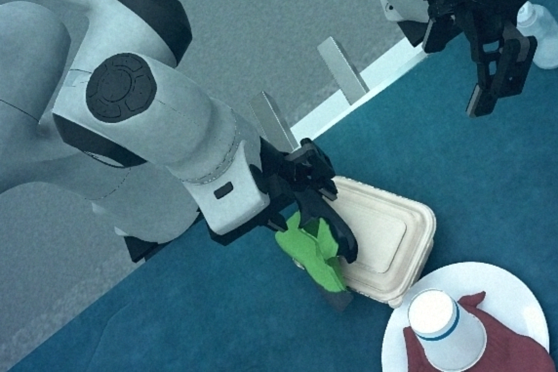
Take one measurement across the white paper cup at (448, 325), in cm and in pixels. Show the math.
Physical span ≈ 6.3 cm
Endpoints: (424, 350), (465, 309)
Apparent span = √((465 - 424)² + (350 - 309)²) = 58 px
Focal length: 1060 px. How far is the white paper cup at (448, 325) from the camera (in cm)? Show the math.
Distance from the camera = focal length · physical span / apparent span = 1060 · 6.3 / 58 = 115.1 cm
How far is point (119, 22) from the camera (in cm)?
104.3
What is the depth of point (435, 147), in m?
1.32
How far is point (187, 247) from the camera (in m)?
1.47
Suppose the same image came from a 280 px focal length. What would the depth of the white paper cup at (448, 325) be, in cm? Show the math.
Distance from the camera = focal length · physical span / apparent span = 280 · 6.3 / 58 = 30.4 cm
